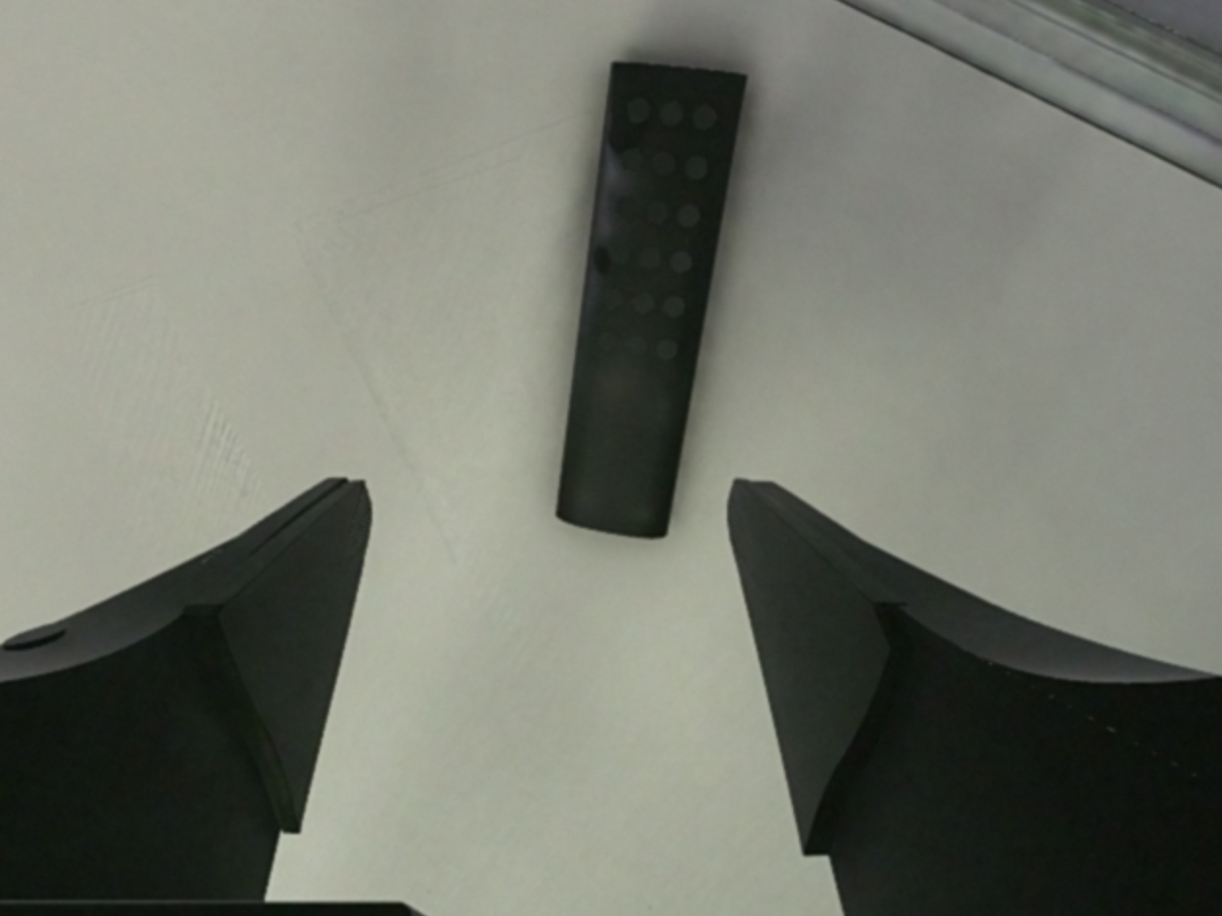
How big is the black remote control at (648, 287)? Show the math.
Physical size ≈ 15.0 cm
Endpoints: (613, 533), (680, 66)
Size in pixels = √((680 - 613)² + (533 - 66)²) = 472 px
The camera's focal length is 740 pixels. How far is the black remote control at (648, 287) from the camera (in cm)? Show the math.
Depth = focal length · physical size / size in pixels = 740 · 15.0 / 472 = 23.5 cm
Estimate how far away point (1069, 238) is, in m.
0.22
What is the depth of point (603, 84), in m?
0.23
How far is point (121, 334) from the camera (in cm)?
28.6
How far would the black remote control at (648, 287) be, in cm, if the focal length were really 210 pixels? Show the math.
Depth = focal length · physical size / size in pixels = 210 · 15.0 / 472 = 6.7 cm
